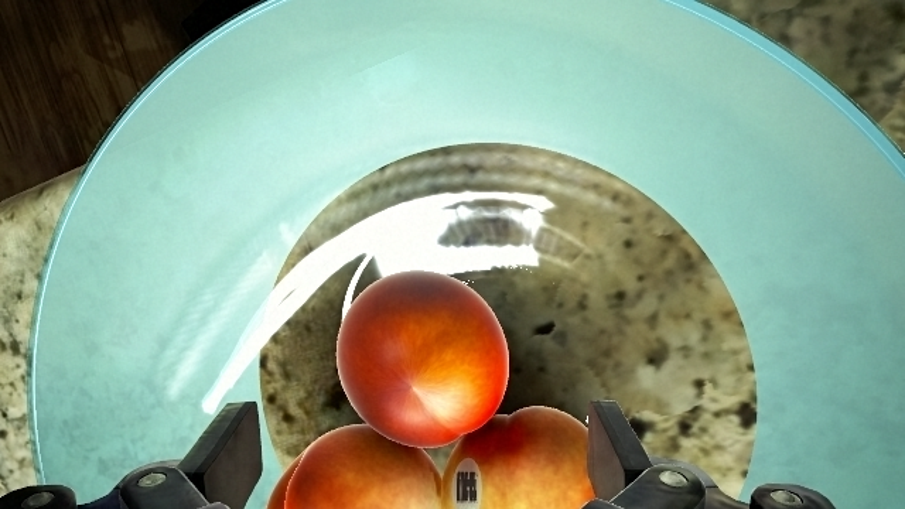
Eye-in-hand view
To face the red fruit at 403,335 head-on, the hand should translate 0.9 cm left and 1.0 cm up.
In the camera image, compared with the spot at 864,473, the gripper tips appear higher.
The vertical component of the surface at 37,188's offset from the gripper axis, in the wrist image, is 5.1 cm up.
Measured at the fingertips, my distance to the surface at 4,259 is 28.9 cm.
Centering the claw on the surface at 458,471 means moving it 1.0 cm right and 4.3 cm down.
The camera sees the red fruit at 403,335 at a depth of 22.1 cm.
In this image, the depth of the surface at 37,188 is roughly 34.0 cm.
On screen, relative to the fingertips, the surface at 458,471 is lower.
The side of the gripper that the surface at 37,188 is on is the left.
